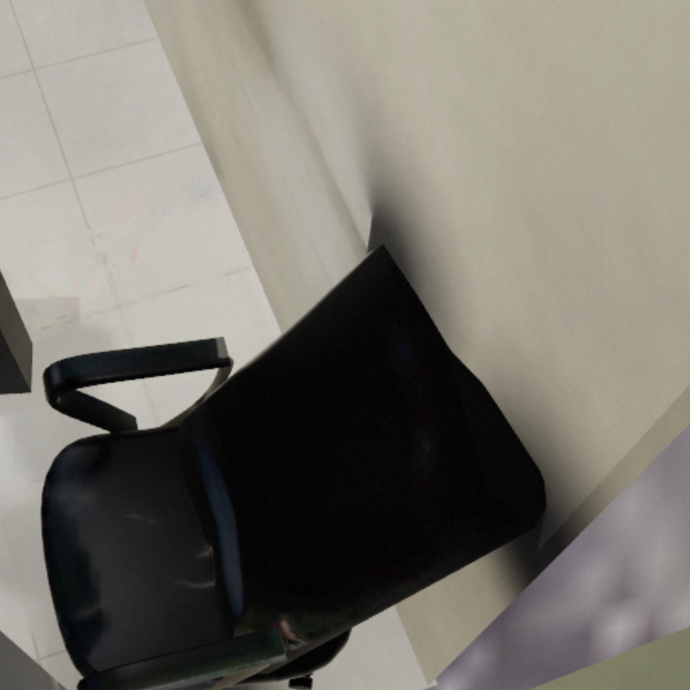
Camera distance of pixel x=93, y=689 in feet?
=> About 4.9 ft from the camera.
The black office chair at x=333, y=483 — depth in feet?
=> 5.1 ft from the camera.
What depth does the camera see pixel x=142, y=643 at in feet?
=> I'd say 5.7 ft.
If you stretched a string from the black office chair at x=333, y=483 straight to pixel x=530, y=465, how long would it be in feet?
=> Estimated: 1.4 ft.
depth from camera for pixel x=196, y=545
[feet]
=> It's about 6.0 ft away.
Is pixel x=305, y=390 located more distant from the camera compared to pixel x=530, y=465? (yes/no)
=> yes
